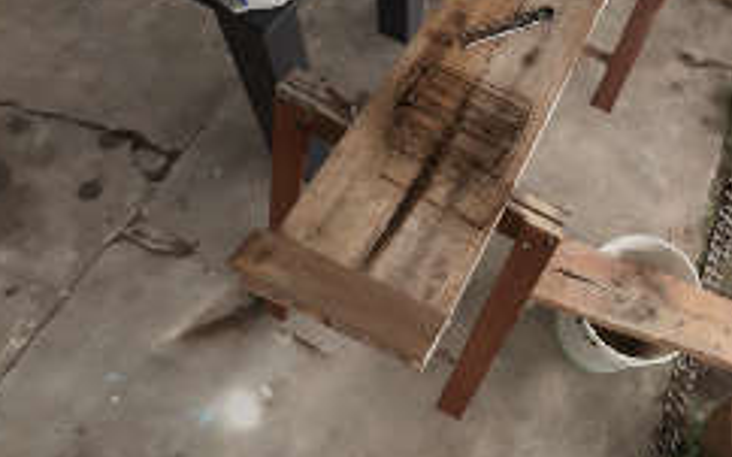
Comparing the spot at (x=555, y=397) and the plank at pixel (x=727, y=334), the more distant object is the spot at (x=555, y=397).
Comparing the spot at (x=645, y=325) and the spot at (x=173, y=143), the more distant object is the spot at (x=173, y=143).
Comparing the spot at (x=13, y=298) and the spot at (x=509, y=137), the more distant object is the spot at (x=13, y=298).
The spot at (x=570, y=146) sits 1.86 m from the camera.
